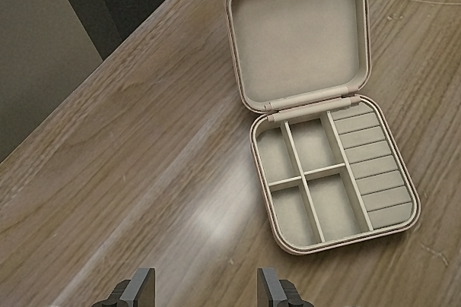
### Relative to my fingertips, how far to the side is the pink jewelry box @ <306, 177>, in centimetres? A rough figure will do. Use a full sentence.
The lateral shift required before the jaws line up with the pink jewelry box is 7 centimetres right.

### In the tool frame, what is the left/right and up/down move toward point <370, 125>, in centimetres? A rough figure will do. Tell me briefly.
The gripper should go 12 centimetres right and 7 centimetres up.

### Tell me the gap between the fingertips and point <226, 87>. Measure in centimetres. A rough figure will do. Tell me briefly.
The distance separating point <226, 87> from the fingertips is 20 centimetres.

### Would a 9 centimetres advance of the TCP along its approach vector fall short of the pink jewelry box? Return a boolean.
True

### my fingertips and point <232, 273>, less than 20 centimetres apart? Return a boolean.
True

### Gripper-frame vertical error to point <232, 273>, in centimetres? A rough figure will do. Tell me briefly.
Shift 3 centimetres down.

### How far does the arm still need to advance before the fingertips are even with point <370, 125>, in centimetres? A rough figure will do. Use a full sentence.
Along the gripper's pointing direction, point <370, 125> lies ahead of the fingertips by 13 centimetres.

